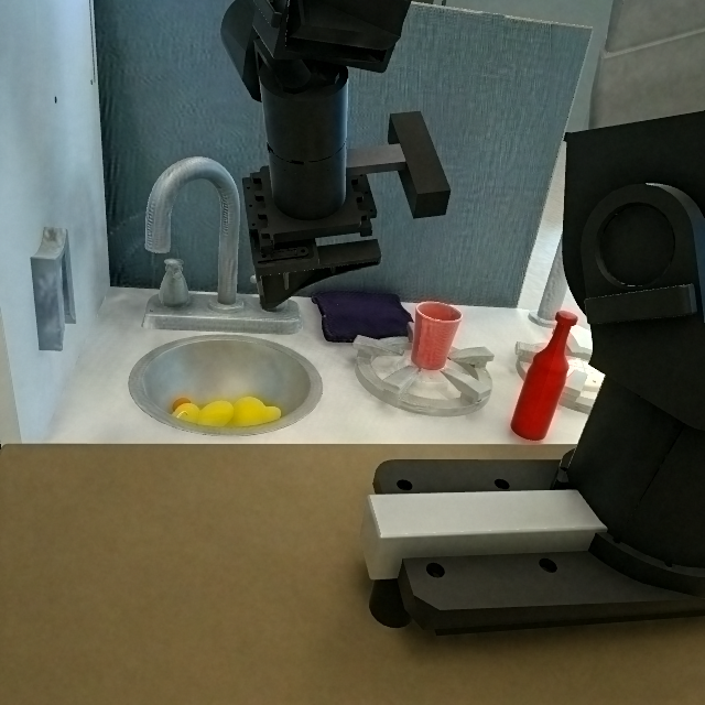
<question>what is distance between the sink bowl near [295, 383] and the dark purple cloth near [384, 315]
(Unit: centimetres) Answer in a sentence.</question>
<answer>From the sink bowl near [295, 383] to the dark purple cloth near [384, 315] it is 15.1 centimeters.</answer>
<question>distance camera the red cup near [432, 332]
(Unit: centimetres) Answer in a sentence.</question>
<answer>Relative to the camera, the red cup near [432, 332] sits at a depth of 52.8 centimeters.</answer>
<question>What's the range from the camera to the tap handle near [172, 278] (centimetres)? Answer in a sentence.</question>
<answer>In this image, the depth of the tap handle near [172, 278] is roughly 57.8 centimeters.</answer>
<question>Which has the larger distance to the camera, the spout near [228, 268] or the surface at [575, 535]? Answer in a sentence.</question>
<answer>Between the surface at [575, 535] and the spout near [228, 268], the one that lies farther from the camera is the spout near [228, 268].</answer>
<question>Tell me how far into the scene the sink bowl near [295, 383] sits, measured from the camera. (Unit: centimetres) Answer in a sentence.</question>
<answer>The estimated depth of the sink bowl near [295, 383] from the camera is 55.7 centimeters.</answer>
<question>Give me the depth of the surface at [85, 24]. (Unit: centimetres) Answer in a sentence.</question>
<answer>From the look of it, the surface at [85, 24] is 49.6 centimeters from the camera.</answer>
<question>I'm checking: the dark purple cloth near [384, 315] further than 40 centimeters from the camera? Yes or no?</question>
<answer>yes</answer>
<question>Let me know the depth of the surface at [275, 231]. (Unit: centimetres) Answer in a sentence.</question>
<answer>From where the picture was taken, the surface at [275, 231] is about 44.4 centimeters away.</answer>
